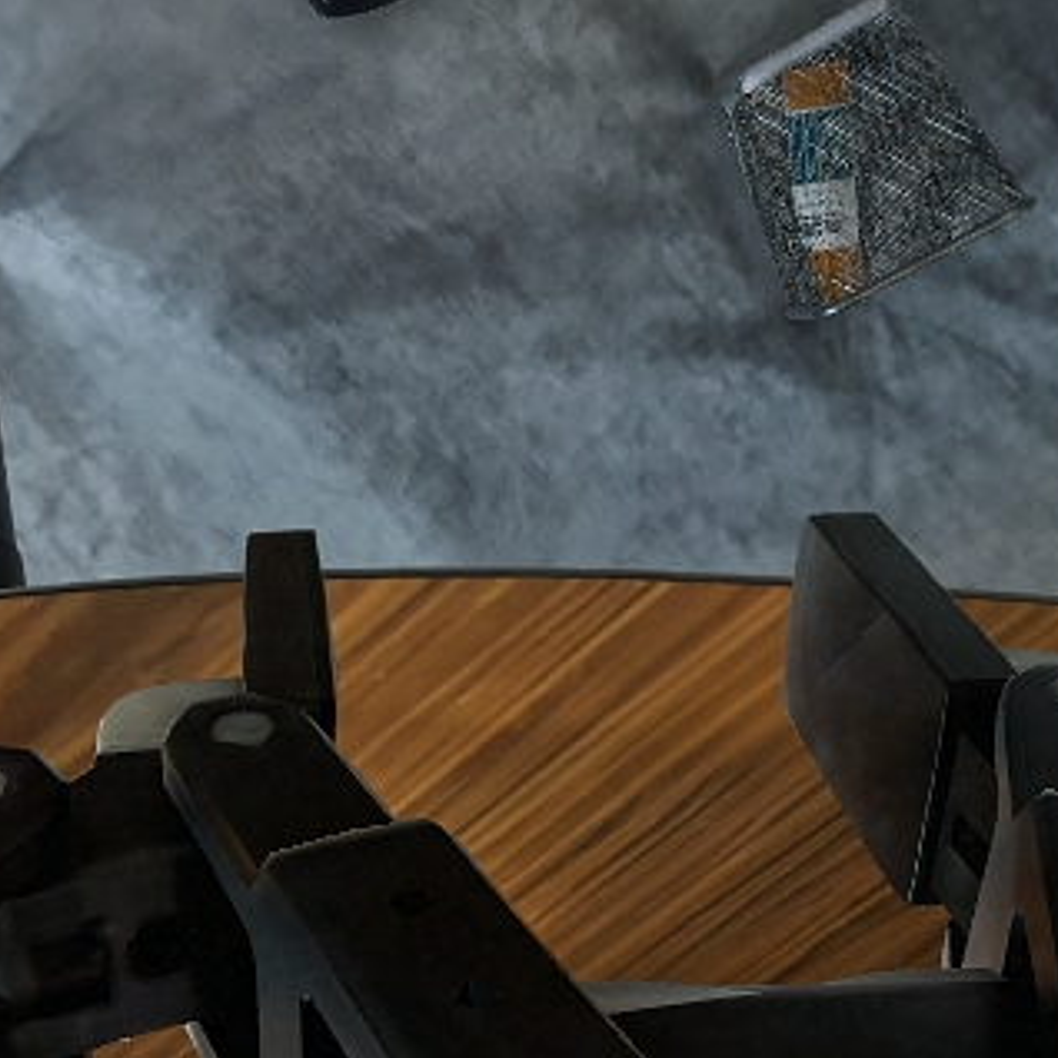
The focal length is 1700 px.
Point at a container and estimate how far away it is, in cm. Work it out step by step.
Location: (746, 138)
Edges: (794, 40), (918, 269)
Apparent span = sqrt((918 - 794)^2 + (269 - 40)^2) = 260 px
Real span: about 10.7 cm
Distance = focal length * real span / apparent span = 1700 * 10.7 / 260 = 70.0 cm
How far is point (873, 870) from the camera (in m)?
0.36
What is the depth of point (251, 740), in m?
0.12
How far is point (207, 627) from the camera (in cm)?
33.2
